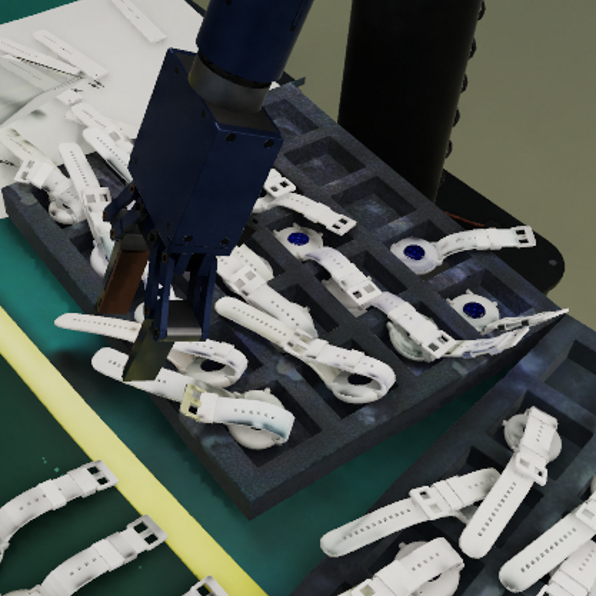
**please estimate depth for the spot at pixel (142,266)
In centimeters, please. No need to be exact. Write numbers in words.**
Sixty centimetres.

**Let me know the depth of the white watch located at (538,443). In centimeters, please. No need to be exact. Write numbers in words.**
Sixty-seven centimetres.

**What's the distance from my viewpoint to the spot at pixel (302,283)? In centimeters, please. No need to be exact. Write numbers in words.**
Seventy-eight centimetres.

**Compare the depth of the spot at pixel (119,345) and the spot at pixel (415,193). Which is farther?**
The spot at pixel (415,193).

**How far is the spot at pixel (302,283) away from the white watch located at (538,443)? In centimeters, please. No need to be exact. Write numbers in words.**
Twenty-four centimetres.

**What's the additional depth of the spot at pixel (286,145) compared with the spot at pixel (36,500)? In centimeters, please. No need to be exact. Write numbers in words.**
Twenty-eight centimetres.

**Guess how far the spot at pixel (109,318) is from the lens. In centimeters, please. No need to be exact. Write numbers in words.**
Seventy-three centimetres.

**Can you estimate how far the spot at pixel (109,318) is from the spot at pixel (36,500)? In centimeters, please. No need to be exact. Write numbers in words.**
Sixteen centimetres.

